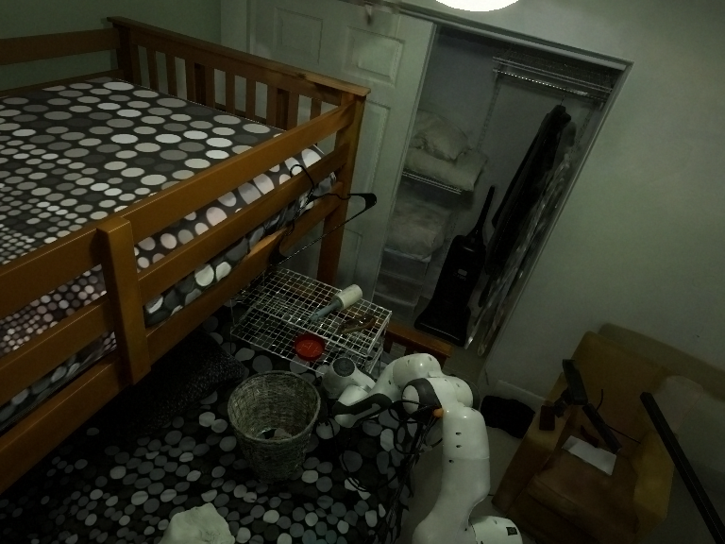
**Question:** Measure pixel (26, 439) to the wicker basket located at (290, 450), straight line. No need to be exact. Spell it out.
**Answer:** seventy-six centimetres

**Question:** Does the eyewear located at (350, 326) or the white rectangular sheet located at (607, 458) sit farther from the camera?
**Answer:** the white rectangular sheet

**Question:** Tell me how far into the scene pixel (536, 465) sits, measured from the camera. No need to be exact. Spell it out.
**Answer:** two hundred ten centimetres

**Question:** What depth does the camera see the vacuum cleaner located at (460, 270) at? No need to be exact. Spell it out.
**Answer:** three hundred twenty-five centimetres

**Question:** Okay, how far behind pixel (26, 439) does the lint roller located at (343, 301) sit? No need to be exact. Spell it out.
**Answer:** eighty-nine centimetres

